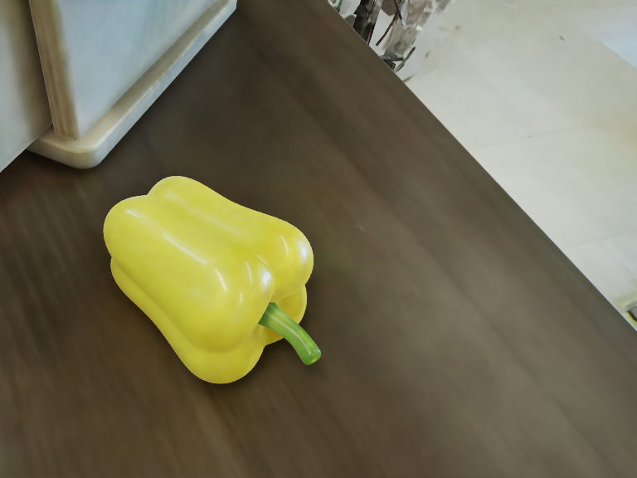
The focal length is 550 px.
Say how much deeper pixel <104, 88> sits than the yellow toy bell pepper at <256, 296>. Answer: approximately 2.6in
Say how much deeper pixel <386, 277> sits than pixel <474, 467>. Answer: approximately 1.5in
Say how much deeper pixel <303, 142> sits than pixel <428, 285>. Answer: approximately 1.4in
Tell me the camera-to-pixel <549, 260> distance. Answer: approximately 9.2in
